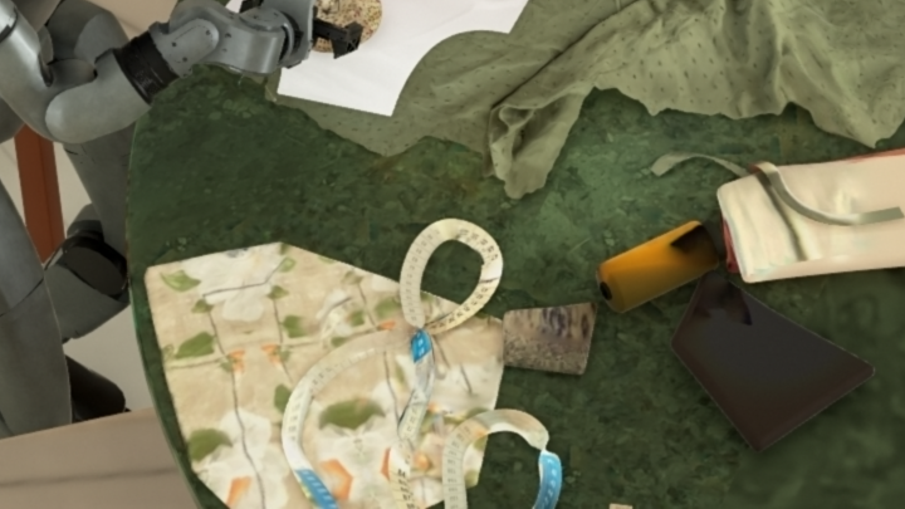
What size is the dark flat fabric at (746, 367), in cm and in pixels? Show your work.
True size ~ 15.7 cm
Edges: (677, 326), (820, 412)
Apparent size = sqrt((820 - 677)**2 + (412 - 326)**2) = 167 px
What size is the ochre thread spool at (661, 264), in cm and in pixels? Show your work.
True size ~ 12.6 cm
Edges: (601, 293), (722, 236)
Apparent size = sqrt((722 - 601)**2 + (293 - 236)**2) = 134 px
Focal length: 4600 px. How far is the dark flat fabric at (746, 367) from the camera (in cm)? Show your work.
Depth = focal length * true size / apparent size = 4600 * 15.7 / 167 = 432.5 cm
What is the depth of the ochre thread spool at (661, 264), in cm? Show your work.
Depth = focal length * true size / apparent size = 4600 * 12.6 / 134 = 432.5 cm
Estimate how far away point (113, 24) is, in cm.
471.0
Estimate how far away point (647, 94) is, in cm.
447.2
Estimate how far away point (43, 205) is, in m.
5.238
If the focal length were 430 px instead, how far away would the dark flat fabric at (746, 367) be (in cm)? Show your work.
Depth = focal length * true size / apparent size = 430 * 15.7 / 167 = 40.4 cm
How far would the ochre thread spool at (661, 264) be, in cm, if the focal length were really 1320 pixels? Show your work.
Depth = focal length * true size / apparent size = 1320 * 12.6 / 134 = 124.1 cm
